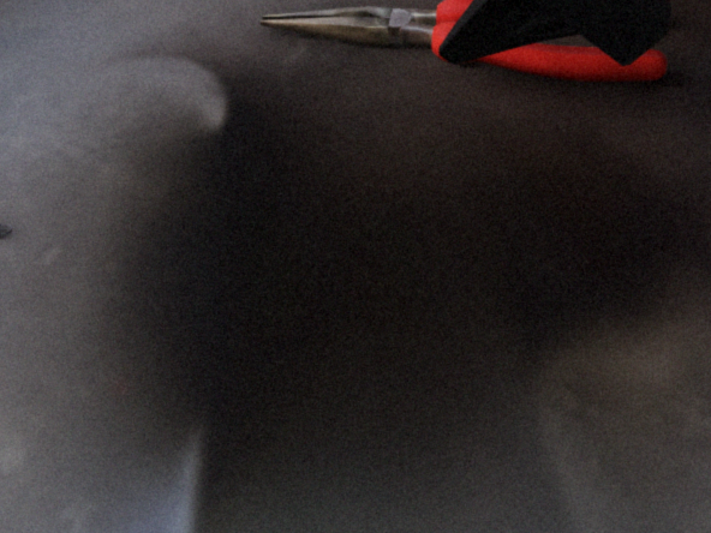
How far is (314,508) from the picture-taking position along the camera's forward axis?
277 millimetres

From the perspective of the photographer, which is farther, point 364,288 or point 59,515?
point 364,288

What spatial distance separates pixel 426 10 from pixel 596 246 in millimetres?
162

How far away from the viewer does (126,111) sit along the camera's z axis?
1.346 feet

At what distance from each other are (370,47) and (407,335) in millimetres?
177

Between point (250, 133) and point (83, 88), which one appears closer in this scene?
point (250, 133)

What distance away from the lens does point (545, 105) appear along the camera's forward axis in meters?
0.394

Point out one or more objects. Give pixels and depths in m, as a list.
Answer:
- red pliers (378, 31): 0.420 m

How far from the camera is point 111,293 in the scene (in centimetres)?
34.1

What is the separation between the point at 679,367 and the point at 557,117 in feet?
0.448

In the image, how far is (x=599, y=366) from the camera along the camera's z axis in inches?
11.94

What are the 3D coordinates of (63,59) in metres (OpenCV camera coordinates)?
(-0.150, -0.107, 0.442)

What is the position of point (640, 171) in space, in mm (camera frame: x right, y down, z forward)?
(122, -41, 363)

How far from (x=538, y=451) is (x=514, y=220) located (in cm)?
10.4

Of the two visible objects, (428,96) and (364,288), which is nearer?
(364,288)

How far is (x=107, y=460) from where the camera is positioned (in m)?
0.296

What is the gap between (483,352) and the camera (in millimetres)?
309

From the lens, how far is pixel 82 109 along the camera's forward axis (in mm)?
413
